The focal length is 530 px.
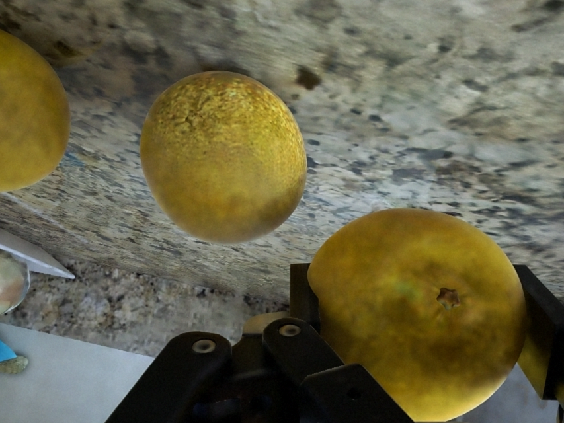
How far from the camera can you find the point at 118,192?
35.9cm

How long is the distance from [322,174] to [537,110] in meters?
0.11

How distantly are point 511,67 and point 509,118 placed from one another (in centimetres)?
2.8

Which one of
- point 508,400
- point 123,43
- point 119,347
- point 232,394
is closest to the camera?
point 232,394

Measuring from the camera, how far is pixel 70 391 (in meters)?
0.70

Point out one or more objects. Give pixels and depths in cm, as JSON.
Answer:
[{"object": "yellow lemon", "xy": [195, 149], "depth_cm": 15.2}]

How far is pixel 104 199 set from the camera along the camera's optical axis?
0.38 meters

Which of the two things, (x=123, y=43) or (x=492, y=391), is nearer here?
(x=492, y=391)

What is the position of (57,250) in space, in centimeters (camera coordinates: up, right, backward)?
(-5.0, -28.6, -68.9)

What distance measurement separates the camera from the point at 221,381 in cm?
11.0

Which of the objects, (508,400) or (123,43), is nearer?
(123,43)

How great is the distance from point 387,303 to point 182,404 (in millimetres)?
53

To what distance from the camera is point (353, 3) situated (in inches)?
5.34

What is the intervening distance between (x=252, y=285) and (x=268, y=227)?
442 mm

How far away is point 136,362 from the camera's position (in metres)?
0.71

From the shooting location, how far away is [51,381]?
70.6cm

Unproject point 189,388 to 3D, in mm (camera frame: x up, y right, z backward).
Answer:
(-33, -17, -99)

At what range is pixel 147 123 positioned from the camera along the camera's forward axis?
162 millimetres
